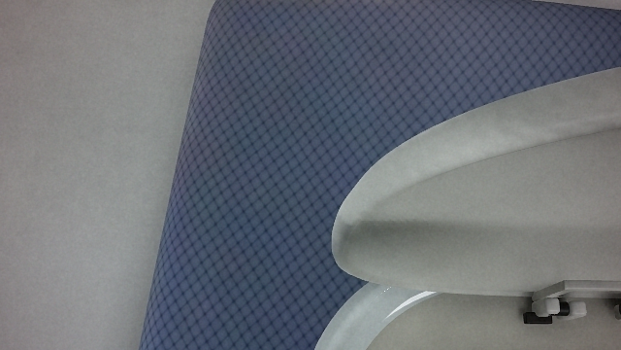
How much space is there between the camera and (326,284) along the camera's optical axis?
1.038 ft

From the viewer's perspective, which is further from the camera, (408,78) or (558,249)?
(408,78)

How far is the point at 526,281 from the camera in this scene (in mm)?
121

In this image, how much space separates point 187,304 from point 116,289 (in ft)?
0.268

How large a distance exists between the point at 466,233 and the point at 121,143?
0.350m

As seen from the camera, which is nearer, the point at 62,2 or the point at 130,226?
the point at 130,226

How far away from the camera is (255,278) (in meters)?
0.318

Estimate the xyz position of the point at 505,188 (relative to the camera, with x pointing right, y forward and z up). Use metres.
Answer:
(0.019, 0.064, -0.001)

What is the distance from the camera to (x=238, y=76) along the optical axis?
349mm

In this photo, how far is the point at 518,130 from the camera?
0.164ft

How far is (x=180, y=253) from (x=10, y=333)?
0.428 feet

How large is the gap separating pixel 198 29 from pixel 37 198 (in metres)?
0.149

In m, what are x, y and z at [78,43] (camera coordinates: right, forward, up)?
(-0.154, 0.422, 0.087)

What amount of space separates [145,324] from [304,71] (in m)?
0.158

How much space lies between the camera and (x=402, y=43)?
0.350m

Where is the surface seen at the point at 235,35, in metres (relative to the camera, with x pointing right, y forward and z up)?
(-0.042, 0.357, 0.078)

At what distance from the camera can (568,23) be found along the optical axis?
0.353 meters

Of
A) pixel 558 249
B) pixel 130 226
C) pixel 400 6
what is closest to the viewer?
pixel 558 249

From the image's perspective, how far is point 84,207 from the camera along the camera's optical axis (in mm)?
392

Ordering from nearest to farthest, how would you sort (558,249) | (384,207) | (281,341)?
(384,207) < (558,249) < (281,341)

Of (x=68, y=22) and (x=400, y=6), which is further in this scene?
(x=68, y=22)

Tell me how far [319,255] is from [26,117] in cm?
22.1

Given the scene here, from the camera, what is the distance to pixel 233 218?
32.7 cm
